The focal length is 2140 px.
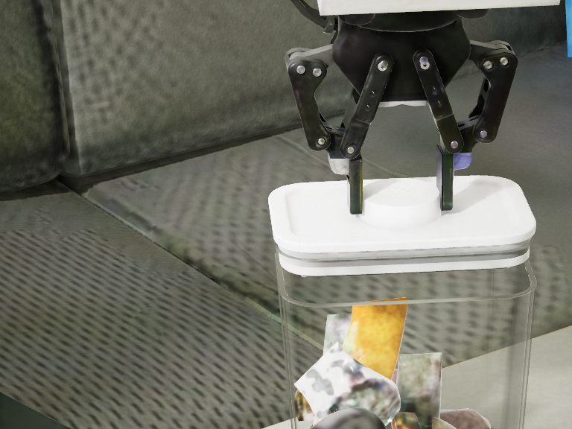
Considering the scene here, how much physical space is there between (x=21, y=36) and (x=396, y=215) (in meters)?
0.749

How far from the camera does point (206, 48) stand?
2102mm

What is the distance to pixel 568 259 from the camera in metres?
1.887

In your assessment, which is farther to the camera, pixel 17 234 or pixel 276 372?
pixel 17 234

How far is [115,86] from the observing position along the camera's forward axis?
6.750 ft

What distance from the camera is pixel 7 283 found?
1804 millimetres

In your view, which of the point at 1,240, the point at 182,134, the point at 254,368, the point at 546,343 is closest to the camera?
the point at 546,343

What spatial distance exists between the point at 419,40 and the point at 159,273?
64.1 cm

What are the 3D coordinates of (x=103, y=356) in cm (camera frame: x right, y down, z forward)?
(-14.2, 11.1, 167.5)

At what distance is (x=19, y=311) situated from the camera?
1745 millimetres

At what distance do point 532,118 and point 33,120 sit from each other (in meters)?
0.515

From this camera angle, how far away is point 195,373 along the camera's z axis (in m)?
1.666

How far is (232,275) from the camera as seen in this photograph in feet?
6.214

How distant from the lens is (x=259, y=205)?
2.032m

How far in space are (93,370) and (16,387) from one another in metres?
0.072

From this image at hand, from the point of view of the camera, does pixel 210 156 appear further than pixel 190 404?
Yes

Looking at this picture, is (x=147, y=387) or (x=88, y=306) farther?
(x=88, y=306)

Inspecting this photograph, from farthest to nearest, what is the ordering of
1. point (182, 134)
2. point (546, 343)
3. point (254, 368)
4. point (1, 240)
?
point (182, 134)
point (1, 240)
point (254, 368)
point (546, 343)

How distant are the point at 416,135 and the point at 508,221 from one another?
0.841 meters

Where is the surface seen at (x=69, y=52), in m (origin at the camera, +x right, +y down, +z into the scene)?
(-0.205, -0.153, 2.030)

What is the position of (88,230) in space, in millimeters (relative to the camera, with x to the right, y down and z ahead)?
(-181, 15, 1968)

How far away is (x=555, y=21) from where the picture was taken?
92.27 inches

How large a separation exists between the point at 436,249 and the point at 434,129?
0.882 metres
